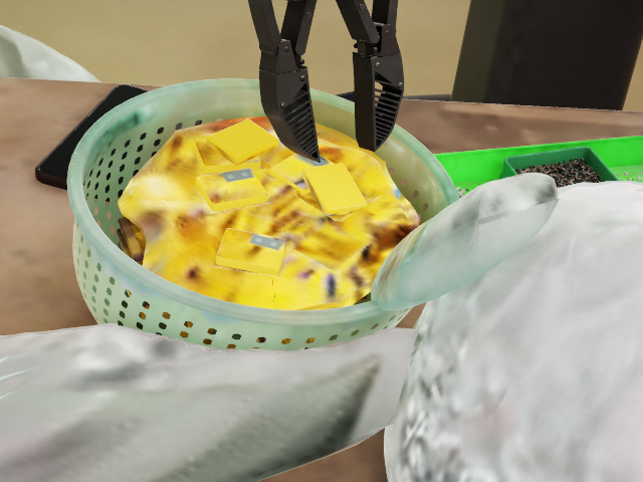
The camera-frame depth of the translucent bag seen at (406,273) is 905 mm.
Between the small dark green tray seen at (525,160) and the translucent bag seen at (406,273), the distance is 354 mm.
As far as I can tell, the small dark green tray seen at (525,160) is 1232 mm from the camera.
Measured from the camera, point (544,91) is 1807 mm away.
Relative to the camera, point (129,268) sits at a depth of 951 mm.
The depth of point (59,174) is 1183 mm.
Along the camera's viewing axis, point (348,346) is 957 mm out.
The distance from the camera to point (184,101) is 1108 mm.
